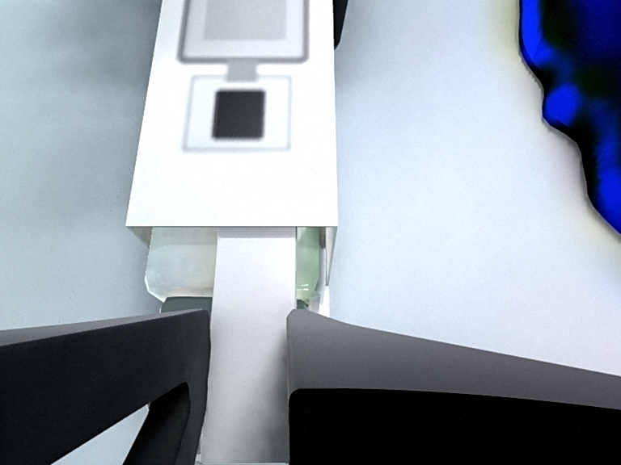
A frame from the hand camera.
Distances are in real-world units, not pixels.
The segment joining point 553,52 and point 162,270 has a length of 14.3 cm.
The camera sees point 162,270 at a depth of 8.7 cm.
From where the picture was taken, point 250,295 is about 8.3 cm away.
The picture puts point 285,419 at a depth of 7.6 cm.
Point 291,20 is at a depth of 10.4 cm.
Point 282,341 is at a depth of 8.0 cm.
